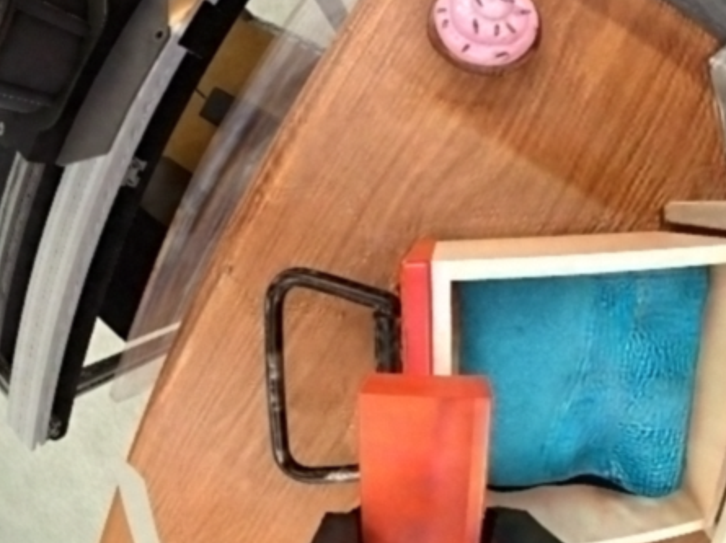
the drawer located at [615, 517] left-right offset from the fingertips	Right: 8 cm
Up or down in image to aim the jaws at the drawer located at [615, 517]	Down
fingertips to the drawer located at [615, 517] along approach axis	4 cm
